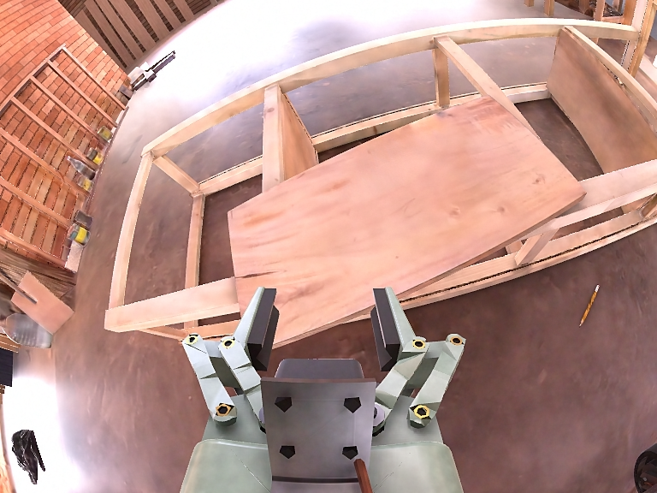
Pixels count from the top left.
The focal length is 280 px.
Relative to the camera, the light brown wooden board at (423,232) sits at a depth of 33.8 cm.
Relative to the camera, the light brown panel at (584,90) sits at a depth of 48.6 cm.
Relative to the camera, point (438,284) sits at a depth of 57.5 cm.
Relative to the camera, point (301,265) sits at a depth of 37.6 cm.
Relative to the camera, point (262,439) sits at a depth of 8.3 cm.
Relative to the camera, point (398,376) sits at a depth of 10.5 cm.
